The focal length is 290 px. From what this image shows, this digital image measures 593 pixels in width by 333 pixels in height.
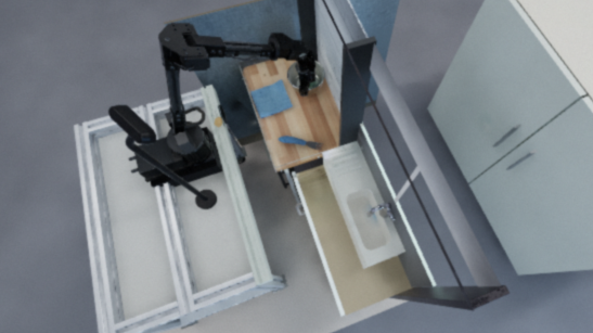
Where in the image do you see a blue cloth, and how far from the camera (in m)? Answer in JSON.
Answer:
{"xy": [271, 101], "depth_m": 0.984}

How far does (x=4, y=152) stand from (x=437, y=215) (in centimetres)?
211.6

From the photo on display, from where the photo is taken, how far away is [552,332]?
102.9 centimetres

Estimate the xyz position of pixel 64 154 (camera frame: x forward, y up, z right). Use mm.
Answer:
(1636, 44, -1107)

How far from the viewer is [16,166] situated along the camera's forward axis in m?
1.638

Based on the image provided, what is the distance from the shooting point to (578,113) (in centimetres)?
69.1

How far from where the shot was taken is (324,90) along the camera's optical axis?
38.92 inches

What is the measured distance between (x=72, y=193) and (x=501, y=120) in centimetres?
188.0

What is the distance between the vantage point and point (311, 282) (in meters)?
1.240

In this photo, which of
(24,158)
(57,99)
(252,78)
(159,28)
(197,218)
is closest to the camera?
(197,218)

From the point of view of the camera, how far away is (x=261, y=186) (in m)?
1.447

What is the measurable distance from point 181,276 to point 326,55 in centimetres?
73.7

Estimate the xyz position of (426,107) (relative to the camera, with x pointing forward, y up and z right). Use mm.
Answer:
(1514, 310, 705)

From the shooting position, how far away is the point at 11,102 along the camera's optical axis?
5.900ft

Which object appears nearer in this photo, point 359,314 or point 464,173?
point 359,314

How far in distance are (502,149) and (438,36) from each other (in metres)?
0.986

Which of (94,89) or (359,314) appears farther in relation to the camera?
(94,89)

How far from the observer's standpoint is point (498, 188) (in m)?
1.080
